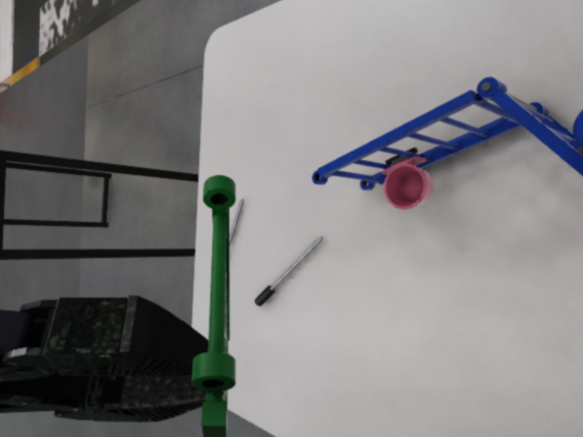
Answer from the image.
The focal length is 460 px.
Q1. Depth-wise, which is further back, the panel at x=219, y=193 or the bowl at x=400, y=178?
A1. The bowl

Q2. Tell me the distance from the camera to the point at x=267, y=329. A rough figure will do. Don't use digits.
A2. Sixty-four centimetres

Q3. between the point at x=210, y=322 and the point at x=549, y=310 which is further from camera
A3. The point at x=549, y=310

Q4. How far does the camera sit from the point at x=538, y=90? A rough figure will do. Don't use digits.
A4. Forty-three centimetres

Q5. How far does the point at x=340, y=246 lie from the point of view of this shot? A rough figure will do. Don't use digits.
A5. Fifty-seven centimetres

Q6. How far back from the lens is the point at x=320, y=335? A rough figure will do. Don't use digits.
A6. Fifty-eight centimetres

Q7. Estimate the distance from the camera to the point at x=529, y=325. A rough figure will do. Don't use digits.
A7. Forty-three centimetres

